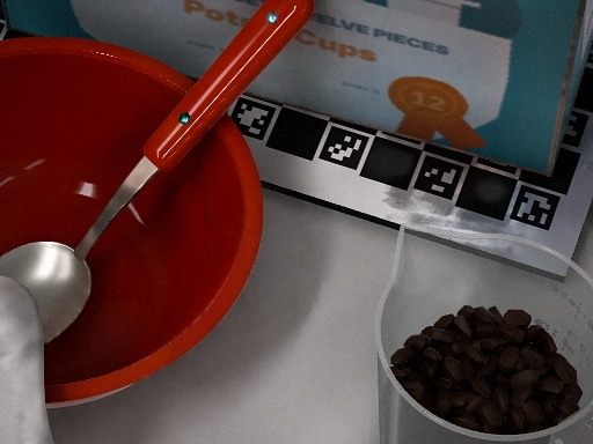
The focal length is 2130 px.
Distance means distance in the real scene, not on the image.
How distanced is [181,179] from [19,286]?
0.340ft

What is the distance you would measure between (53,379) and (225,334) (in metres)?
0.068

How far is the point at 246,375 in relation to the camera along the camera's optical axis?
803 mm

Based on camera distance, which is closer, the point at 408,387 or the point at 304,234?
the point at 408,387

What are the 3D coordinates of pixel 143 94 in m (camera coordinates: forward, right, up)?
(0.820, -0.059, 0.049)

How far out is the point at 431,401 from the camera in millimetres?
754

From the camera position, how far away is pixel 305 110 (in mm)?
864

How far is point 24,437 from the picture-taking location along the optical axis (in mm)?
705

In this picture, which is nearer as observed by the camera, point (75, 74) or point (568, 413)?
point (568, 413)

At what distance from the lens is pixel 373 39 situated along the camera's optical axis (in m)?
0.810

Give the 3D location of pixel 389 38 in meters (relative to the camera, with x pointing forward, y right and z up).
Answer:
(0.807, 0.035, 0.069)

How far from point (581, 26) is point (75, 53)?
193mm

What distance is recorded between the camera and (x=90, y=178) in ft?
2.762

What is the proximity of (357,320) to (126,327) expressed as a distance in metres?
0.088

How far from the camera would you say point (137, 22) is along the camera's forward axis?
85.0 centimetres

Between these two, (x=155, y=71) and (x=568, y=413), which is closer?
(x=568, y=413)

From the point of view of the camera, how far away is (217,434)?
2.585 feet
